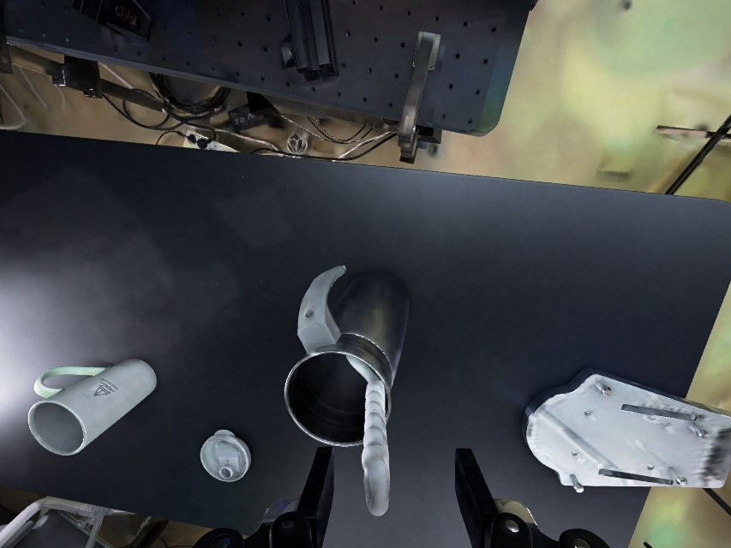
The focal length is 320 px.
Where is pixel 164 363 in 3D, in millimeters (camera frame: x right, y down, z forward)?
(-332, 149, 551)

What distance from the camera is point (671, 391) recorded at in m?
0.422

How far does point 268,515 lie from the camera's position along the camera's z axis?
112 mm

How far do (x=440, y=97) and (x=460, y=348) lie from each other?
33.1 cm

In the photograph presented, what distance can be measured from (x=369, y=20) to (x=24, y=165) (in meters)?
0.549

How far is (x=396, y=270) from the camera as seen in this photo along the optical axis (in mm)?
447

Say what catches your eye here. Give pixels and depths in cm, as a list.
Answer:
- plastic lid (225, 457): 56.6 cm
- white twisted utensil (370, 455): 14.0 cm
- silver metal container (339, 390): 31.8 cm
- metal mounting plate (644, 425): 41.8 cm
- white mug (80, 411): 44.1 cm

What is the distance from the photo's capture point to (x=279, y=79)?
366mm

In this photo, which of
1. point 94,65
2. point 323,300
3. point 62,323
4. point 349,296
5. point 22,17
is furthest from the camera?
point 62,323

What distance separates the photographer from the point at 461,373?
46.8 cm

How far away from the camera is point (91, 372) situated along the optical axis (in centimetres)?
52.5

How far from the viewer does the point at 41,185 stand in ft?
1.666

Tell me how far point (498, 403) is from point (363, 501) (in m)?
0.298

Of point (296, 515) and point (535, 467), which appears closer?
point (296, 515)

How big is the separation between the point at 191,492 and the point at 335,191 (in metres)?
0.620

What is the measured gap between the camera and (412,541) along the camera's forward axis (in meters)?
0.559

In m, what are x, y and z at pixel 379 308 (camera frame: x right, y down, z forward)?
(0.016, 0.035, 0.323)
